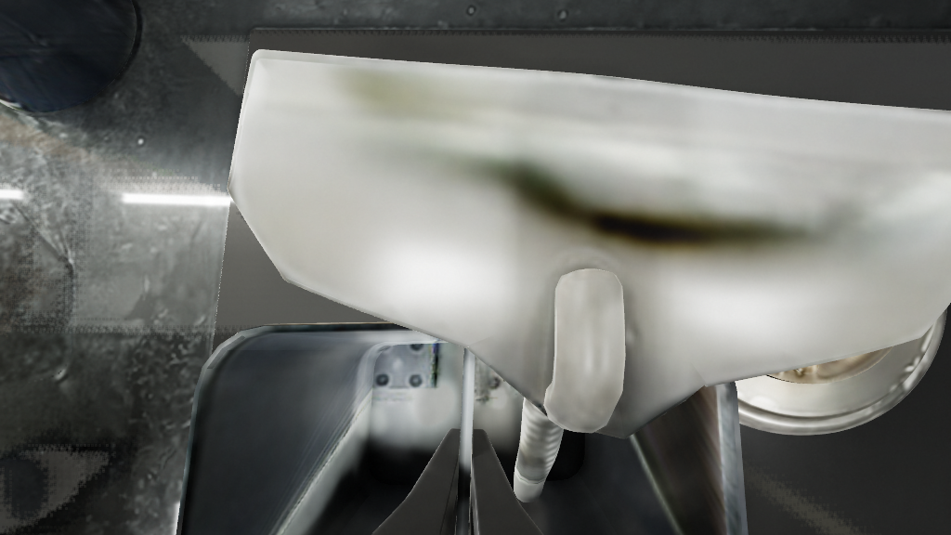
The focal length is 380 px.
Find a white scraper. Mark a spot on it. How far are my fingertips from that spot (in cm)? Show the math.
Where the fingertips would meet: pixel (466, 446), depth ≈ 10.4 cm
White scraper: pixel (653, 265), depth ≈ 7.3 cm
Forward = object depth − fingertip depth = 7.3 − 10.4 = -3.1 cm
Right of the fingertips ≈ 3.7 cm
Down from the fingertips ≈ -5.0 cm
Total distance = √(forward² + right² + down²) = √((-3.1)² + 3.7² + (-5.0)²) = 6.9 cm
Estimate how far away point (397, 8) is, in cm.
25.9
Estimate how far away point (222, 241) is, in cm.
24.0
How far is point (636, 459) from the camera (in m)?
0.13
